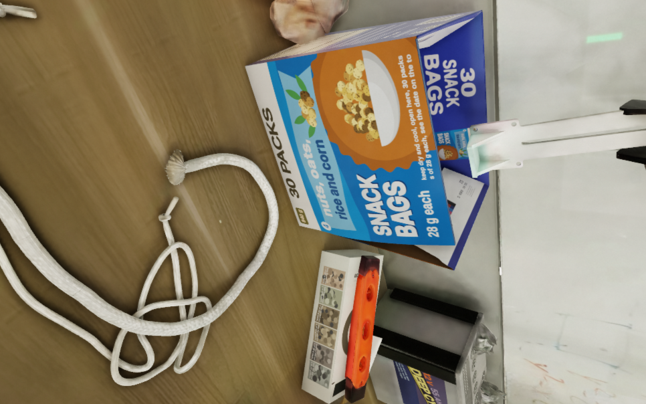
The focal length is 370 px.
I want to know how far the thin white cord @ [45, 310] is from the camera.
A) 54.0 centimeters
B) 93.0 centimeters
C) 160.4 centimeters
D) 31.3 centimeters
D) 31.3 centimeters
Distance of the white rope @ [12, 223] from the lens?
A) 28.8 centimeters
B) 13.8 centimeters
A) 28.8 centimeters
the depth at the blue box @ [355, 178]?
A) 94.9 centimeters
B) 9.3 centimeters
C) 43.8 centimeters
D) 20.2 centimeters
C) 43.8 centimeters
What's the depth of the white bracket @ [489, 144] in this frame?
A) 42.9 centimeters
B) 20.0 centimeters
A) 42.9 centimeters
